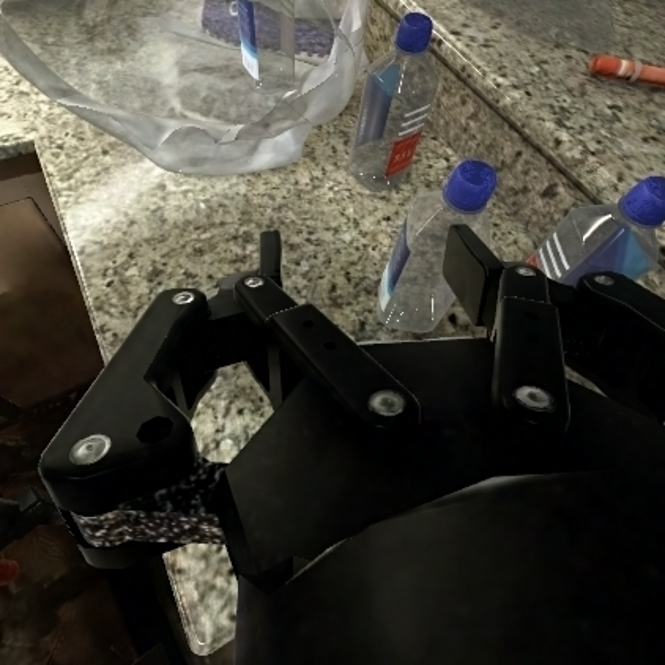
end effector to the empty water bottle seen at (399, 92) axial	28.6 centimetres.
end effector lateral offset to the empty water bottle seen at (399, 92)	8.3 centimetres to the right.
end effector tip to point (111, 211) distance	39.5 centimetres.
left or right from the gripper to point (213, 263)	Left.
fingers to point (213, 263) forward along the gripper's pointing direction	25.3 centimetres.
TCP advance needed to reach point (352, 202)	33.3 centimetres.
